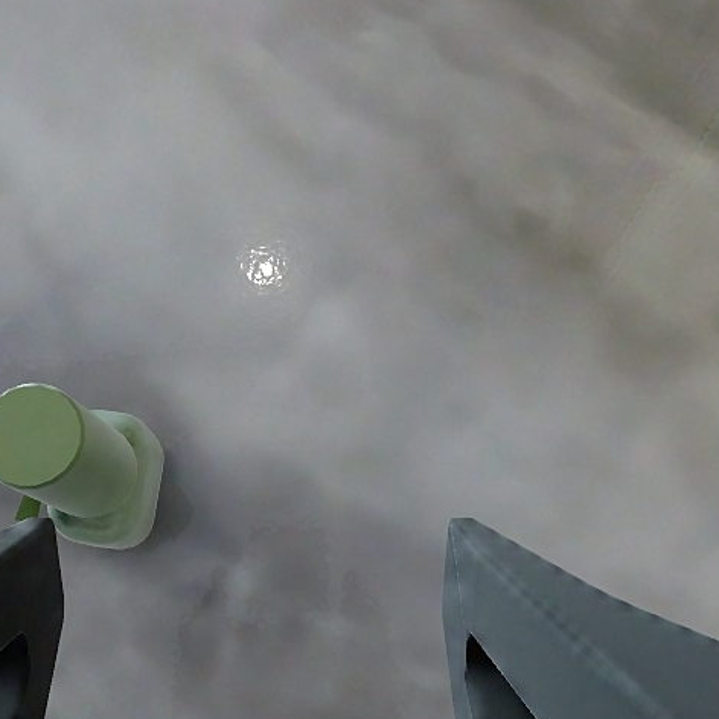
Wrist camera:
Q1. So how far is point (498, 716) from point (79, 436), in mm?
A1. 87 mm

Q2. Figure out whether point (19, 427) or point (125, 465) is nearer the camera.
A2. point (19, 427)

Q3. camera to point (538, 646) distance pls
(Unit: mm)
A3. 73 mm

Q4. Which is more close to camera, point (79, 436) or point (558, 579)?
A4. point (558, 579)

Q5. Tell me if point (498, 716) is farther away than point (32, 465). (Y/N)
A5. N

